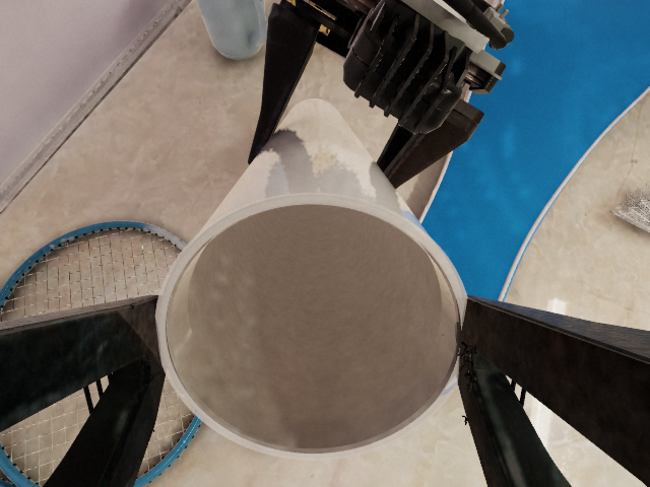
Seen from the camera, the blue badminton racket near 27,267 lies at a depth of 38.9 cm.
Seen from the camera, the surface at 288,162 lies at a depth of 10.6 cm.
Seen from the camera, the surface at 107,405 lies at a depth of 7.5 cm.
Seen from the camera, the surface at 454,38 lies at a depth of 12.7 cm.
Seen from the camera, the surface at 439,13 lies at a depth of 12.3 cm.
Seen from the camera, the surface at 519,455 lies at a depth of 6.9 cm.
